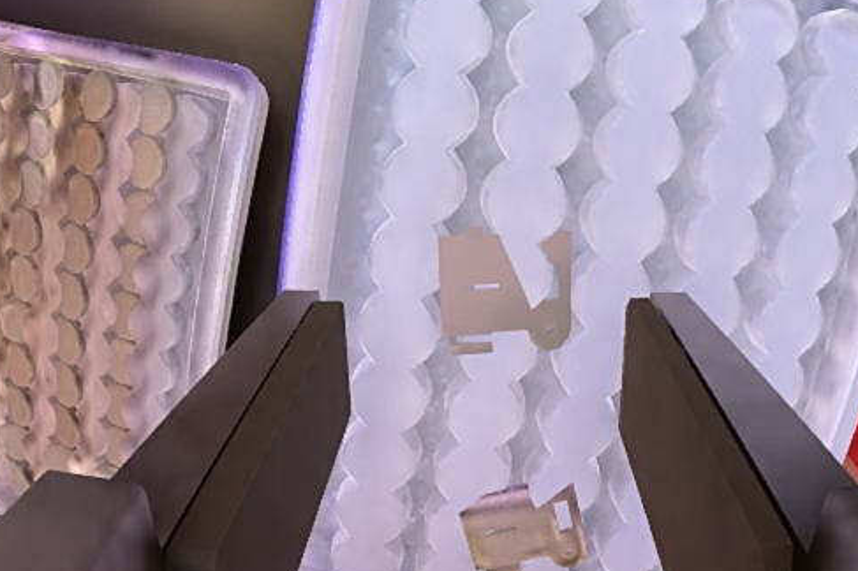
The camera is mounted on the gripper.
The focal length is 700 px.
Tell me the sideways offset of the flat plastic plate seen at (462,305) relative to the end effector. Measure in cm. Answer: 0.3 to the left
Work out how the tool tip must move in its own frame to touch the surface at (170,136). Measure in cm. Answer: 6.5 to the left, 1.7 up, 6.5 forward
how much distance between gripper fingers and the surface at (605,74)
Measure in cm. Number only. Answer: 5.0
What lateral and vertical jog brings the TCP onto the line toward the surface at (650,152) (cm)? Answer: 2.4 to the right, 1.9 up
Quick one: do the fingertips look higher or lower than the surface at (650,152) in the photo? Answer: lower
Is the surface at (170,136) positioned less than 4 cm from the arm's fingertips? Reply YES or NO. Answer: NO
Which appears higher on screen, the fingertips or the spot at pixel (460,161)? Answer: the spot at pixel (460,161)
